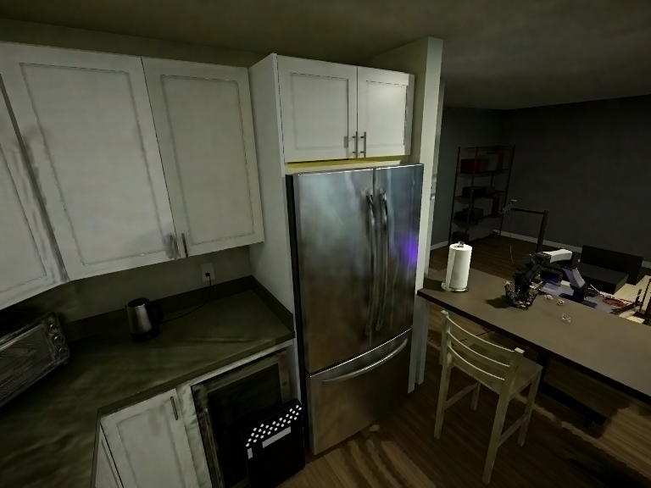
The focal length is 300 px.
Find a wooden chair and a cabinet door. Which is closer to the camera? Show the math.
Wooden chair: pixel (499, 372), depth ≈ 172.4 cm
Cabinet door: pixel (170, 241), depth ≈ 143.5 cm
Depths: 143.5 < 172.4
Closer: cabinet door
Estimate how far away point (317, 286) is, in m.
1.521
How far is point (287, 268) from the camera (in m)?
1.551
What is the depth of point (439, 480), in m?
1.753
